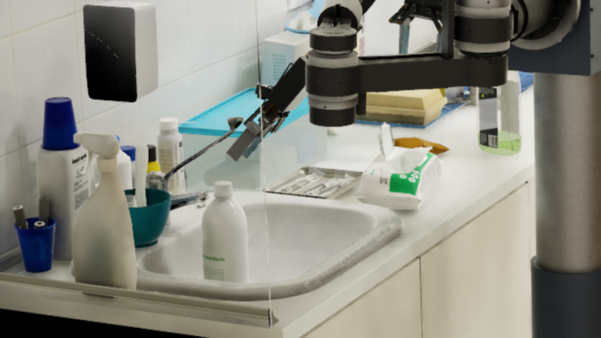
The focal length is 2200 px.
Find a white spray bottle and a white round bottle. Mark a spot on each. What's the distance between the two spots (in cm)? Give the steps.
White spray bottle: pixel (96, 266), depth: about 366.9 cm
White round bottle: pixel (226, 232), depth: about 386.5 cm
Offset in the image plane: about 21.7 cm
Depth offset = 386.5 - 366.9 = 19.6 cm
Straight-line distance = sqrt(offset in the image plane^2 + depth offset^2) = sqrt(21.7^2 + 19.6^2) = 29.2 cm
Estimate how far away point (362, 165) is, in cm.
443.8
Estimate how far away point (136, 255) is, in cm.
385.4
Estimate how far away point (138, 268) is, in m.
3.786
